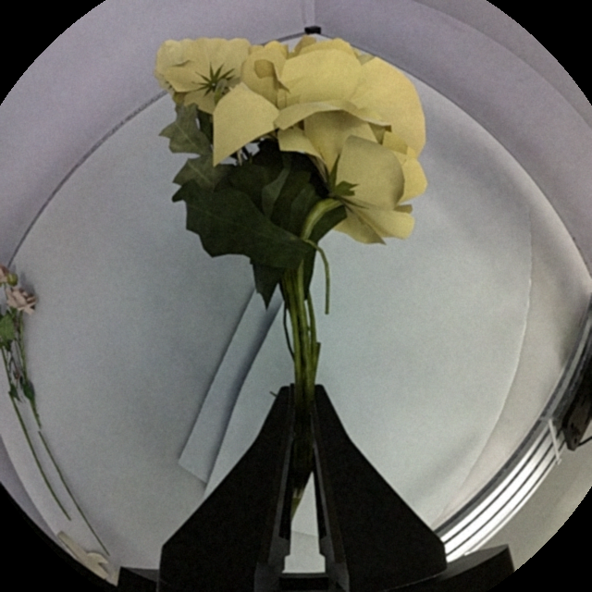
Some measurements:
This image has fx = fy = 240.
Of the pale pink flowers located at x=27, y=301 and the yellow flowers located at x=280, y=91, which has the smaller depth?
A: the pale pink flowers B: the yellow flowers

B: the yellow flowers

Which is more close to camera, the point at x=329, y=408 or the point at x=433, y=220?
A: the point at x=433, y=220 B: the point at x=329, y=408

B: the point at x=329, y=408

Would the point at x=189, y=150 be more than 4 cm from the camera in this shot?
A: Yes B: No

A: Yes

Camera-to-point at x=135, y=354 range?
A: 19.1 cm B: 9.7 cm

A: 19.1 cm

